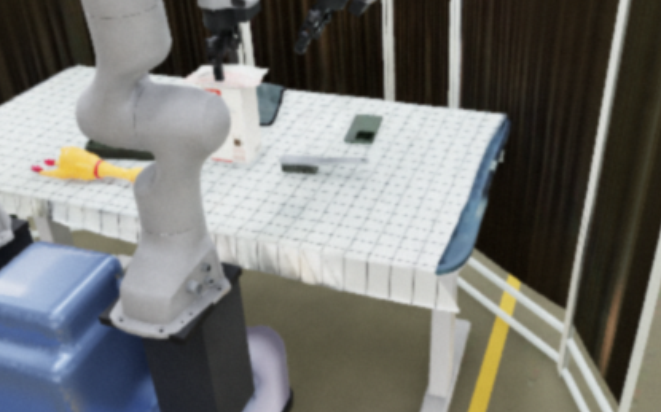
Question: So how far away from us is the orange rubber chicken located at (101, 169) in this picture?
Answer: 5.4ft.

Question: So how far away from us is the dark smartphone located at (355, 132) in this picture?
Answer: 5.9ft.

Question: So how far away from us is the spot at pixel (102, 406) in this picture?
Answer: 4.5ft.

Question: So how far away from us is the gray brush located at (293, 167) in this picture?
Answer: 5.4ft.

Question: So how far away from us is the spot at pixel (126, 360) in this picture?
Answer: 4.7ft.

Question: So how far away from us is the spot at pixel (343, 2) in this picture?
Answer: 4.7ft.

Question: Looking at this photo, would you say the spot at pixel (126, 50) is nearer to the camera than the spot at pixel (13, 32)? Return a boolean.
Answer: True

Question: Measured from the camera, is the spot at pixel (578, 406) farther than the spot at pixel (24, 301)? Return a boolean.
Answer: True

